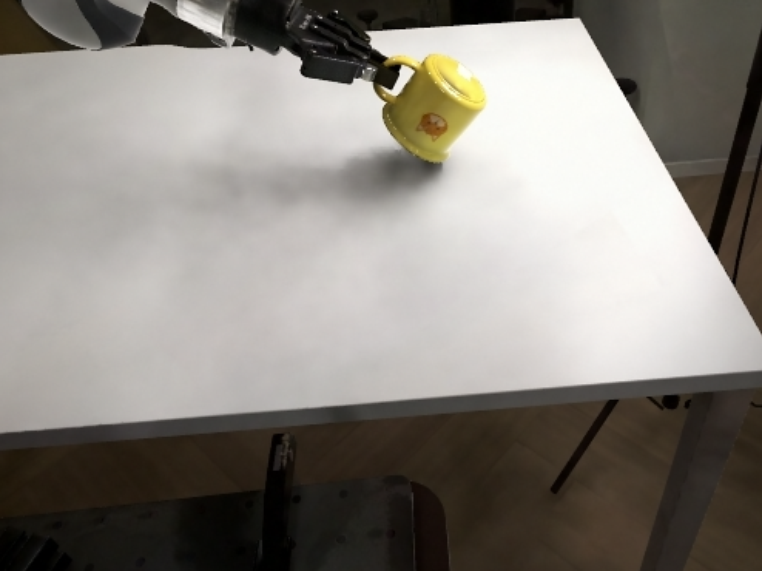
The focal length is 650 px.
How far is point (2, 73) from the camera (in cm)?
105.5
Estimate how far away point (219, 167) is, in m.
0.806
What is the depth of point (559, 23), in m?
1.127
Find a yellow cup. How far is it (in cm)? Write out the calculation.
Location: (431, 122)
Opposite edges: (394, 138), (453, 59)
Apparent span = sqrt((453 - 394)^2 + (138 - 59)^2) = 99 px
Real span: about 11.4 cm
Depth = focal length * real span / apparent span = 650 * 11.4 / 99 = 74.8 cm
